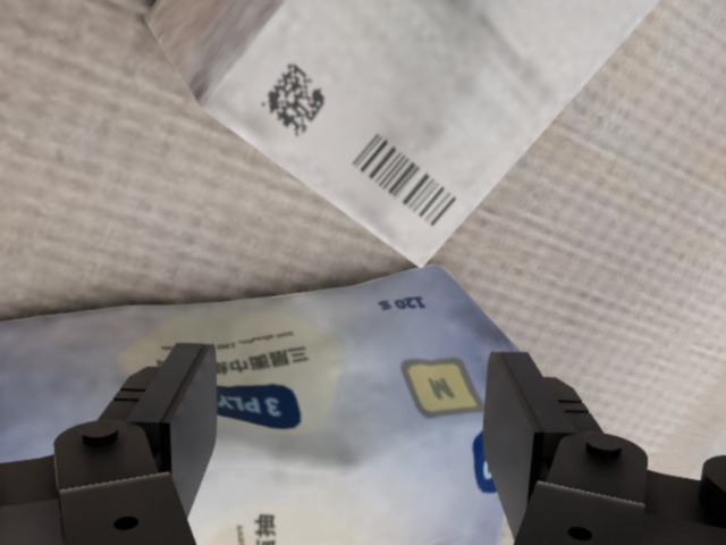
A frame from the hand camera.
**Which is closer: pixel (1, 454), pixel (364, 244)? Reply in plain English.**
Looking at pixel (1, 454) and pixel (364, 244), the camera sits closer to pixel (1, 454).

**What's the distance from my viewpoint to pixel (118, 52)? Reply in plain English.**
The camera is separated from pixel (118, 52) by 10.8 inches.

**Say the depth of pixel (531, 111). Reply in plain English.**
From the lens, pixel (531, 111) is about 8.9 inches away.

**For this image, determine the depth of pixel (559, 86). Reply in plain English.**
In camera coordinates, pixel (559, 86) has a depth of 8.8 inches.

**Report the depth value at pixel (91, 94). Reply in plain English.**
Along the camera's viewing axis, pixel (91, 94) is 10.9 inches out.

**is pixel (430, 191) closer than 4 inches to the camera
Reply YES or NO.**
NO

